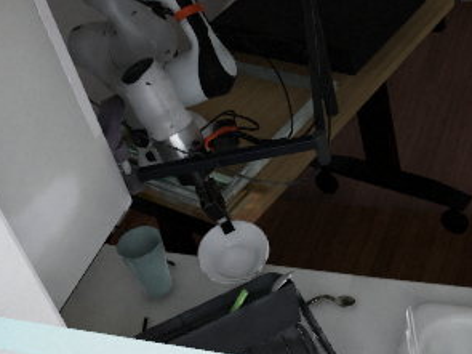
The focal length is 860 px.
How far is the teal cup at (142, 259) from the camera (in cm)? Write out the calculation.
Actual span: about 14.4 cm
Edges: (135, 227), (152, 297)
Span in pixels = sqrt((152 - 135)^2 + (297 - 227)^2) = 72 px
Depth = focal length * actual span / span in pixels = 860 * 14.4 / 72 = 172.0 cm
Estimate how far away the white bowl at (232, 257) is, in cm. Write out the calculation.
Actual span: about 13.3 cm
Edges: (208, 276), (257, 227)
Span in pixels = sqrt((257 - 208)^2 + (276 - 227)^2) = 69 px
Depth = focal length * actual span / span in pixels = 860 * 13.3 / 69 = 165.8 cm
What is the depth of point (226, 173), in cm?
204.6
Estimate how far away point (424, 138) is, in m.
3.36
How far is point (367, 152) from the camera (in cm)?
294.3
